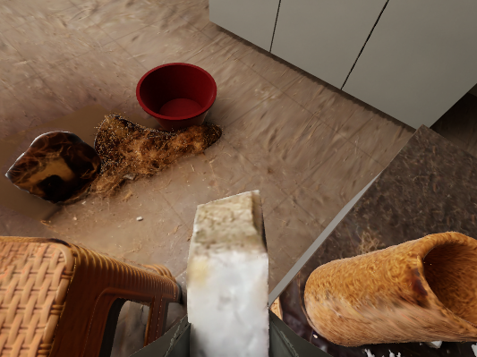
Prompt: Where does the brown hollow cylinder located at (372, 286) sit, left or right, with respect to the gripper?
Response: Right

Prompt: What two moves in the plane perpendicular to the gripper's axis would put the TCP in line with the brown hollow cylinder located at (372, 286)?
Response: Right: 13 centimetres and down: 10 centimetres

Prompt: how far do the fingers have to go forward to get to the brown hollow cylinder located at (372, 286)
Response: 10 centimetres

